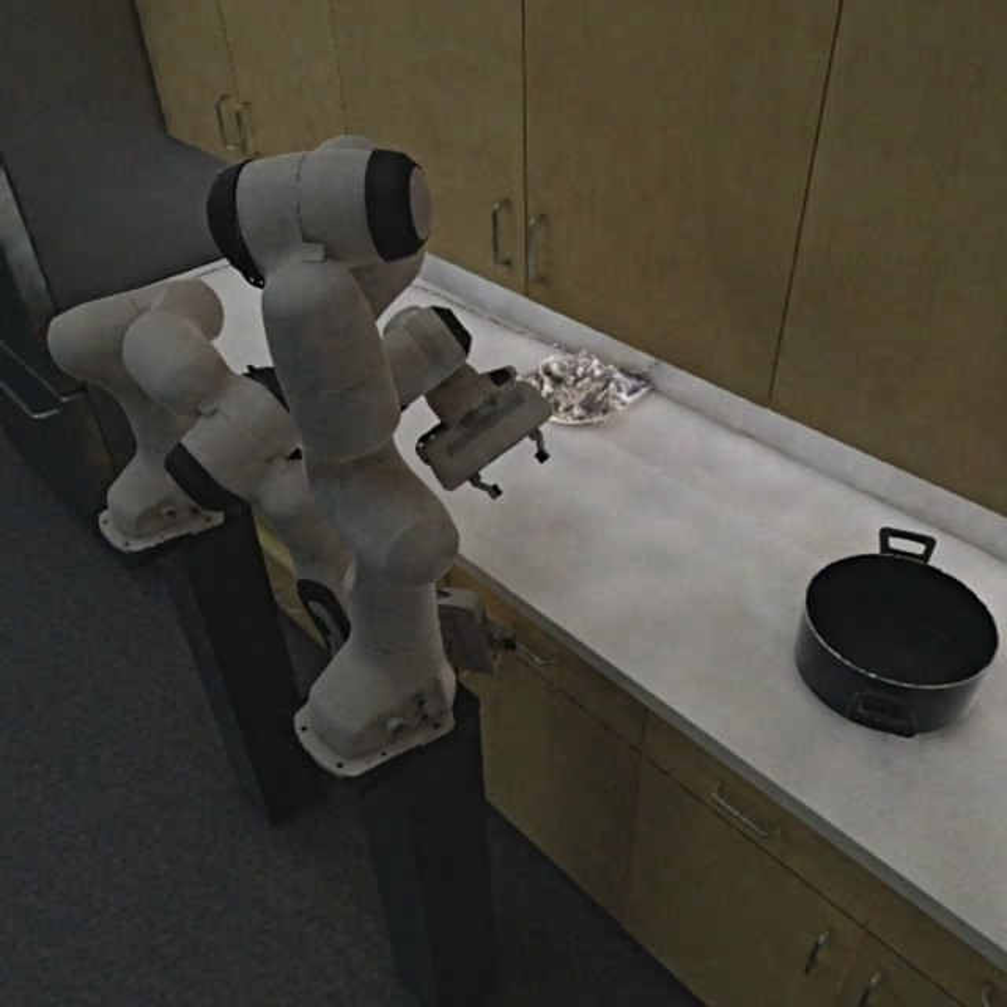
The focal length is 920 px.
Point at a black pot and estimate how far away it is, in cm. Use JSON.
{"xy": [869, 617], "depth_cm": 135.9}
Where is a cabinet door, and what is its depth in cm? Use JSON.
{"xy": [669, 150], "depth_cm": 114.4}
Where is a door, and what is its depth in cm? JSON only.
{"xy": [789, 952], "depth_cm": 136.7}
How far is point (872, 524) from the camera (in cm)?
152.6
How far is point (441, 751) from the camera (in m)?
1.269
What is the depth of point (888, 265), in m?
1.001
